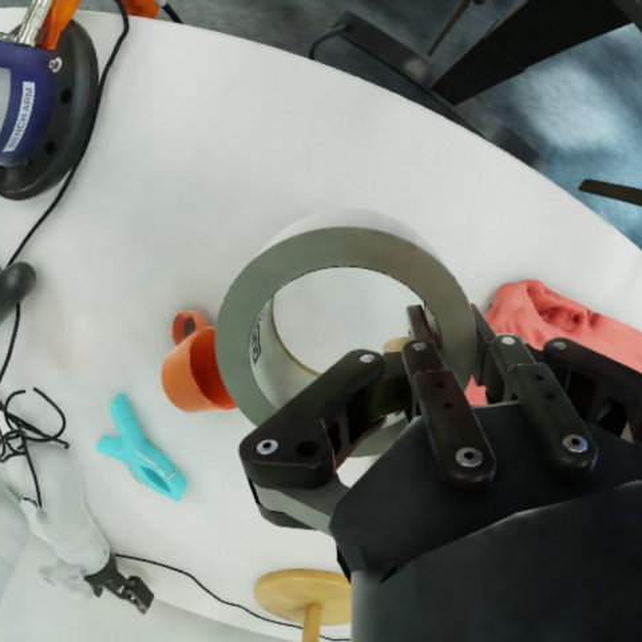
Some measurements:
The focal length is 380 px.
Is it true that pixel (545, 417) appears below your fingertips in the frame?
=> yes
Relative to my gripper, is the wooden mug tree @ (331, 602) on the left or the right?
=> left
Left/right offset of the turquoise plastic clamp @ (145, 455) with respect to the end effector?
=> 23.3cm left
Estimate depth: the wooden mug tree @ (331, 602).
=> 40.5cm
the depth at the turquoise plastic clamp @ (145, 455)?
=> 30.8cm
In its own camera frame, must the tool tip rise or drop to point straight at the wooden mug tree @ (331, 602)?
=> down
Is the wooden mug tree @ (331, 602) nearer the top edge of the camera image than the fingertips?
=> no
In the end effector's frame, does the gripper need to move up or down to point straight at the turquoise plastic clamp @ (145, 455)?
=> down
